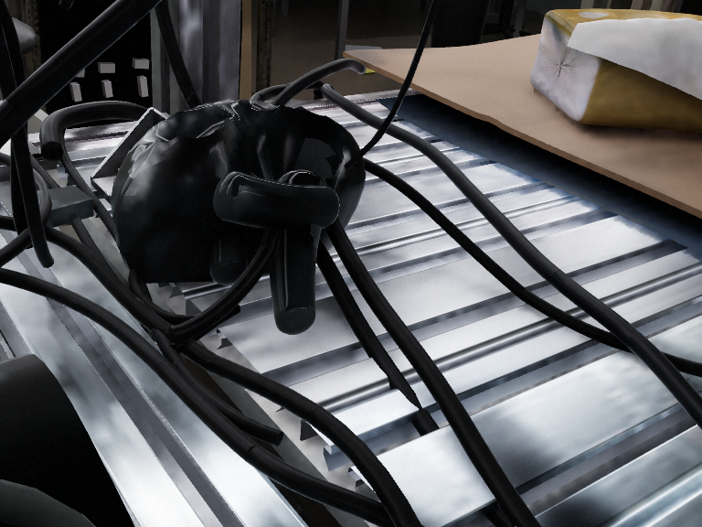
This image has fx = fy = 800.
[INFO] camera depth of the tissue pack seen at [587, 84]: 18 inches.
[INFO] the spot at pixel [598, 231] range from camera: 15 inches.
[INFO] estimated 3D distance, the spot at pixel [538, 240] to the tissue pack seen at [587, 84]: 5 inches.
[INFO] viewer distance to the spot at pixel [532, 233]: 15 inches.
